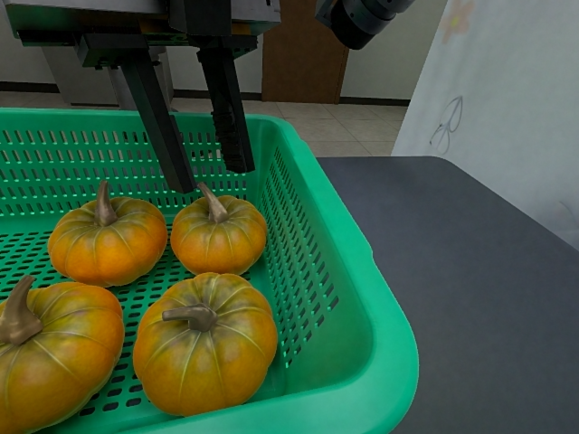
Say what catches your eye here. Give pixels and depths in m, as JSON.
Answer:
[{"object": "orange pumpkin", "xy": [223, 249], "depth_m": 0.191}]

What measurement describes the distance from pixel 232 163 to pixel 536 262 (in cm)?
33.7

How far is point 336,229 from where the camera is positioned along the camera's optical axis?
13.6 cm

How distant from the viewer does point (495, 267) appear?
273 millimetres

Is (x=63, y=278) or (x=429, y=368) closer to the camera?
(x=429, y=368)

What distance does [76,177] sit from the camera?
0.804ft

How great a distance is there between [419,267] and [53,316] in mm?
285

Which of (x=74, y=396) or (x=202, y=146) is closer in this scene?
(x=74, y=396)

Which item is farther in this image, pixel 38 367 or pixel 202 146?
pixel 202 146

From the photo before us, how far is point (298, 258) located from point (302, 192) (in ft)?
0.143

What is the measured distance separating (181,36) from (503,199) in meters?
0.453

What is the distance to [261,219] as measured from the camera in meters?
0.223

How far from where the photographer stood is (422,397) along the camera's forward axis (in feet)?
0.565

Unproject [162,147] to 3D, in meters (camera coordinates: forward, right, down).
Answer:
(0.159, -0.077, -0.042)

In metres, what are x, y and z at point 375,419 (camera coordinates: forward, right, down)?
(0.074, 0.024, 0.057)

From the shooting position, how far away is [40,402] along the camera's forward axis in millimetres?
117

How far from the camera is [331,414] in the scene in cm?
7.4

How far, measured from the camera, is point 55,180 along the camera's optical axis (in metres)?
0.241
